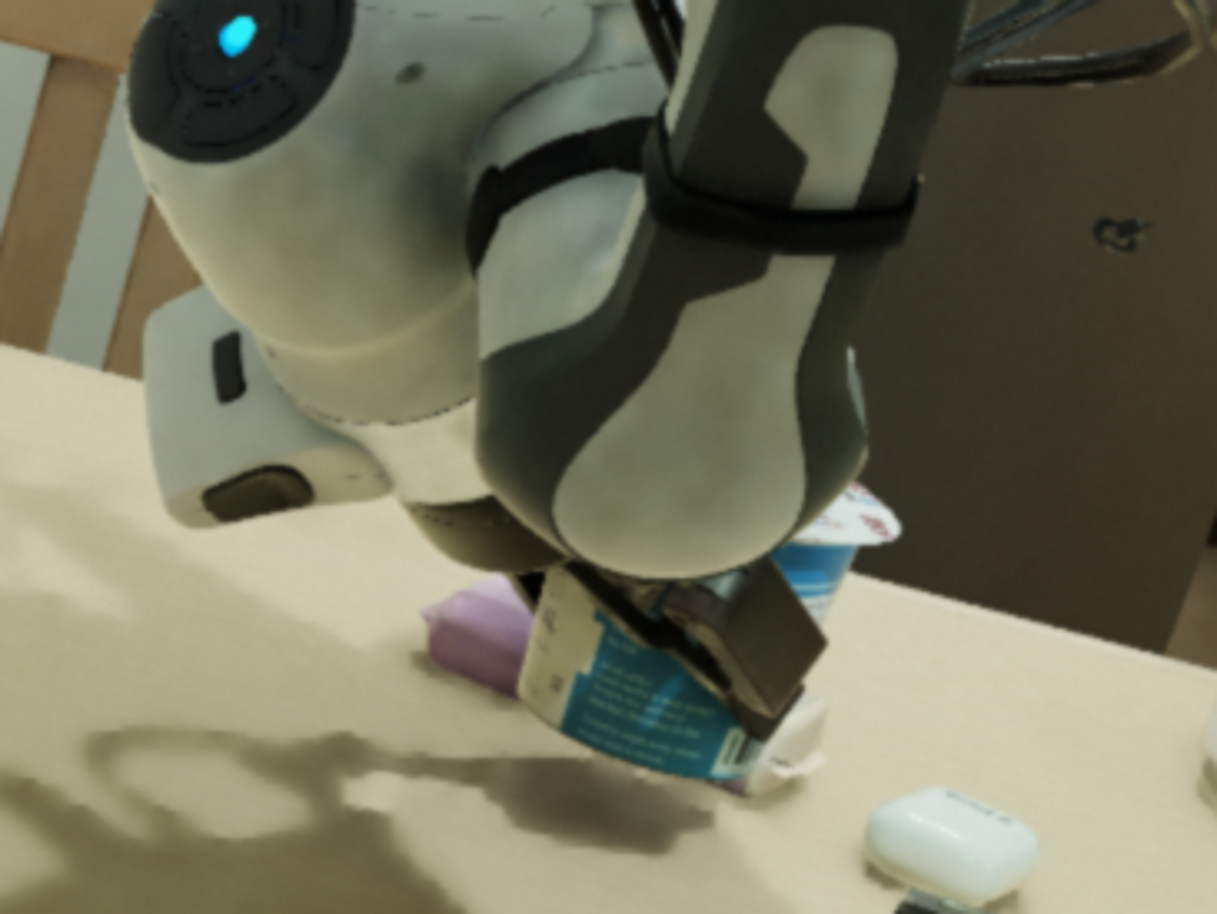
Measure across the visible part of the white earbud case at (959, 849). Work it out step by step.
Actual size ≈ 5.1 cm
Edge pixels: (874, 810), (1027, 881)
Apparent size = √((1027 - 874)² + (881 - 810)²) = 169 px
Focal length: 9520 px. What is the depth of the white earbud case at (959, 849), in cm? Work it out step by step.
Distance = focal length · actual size / apparent size = 9520 · 5.1 / 169 = 287.3 cm
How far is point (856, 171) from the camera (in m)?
2.349
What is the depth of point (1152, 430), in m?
4.452
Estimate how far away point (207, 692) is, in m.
2.726
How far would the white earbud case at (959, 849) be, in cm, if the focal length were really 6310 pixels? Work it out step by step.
Distance = focal length · actual size / apparent size = 6310 · 5.1 / 169 = 190.4 cm
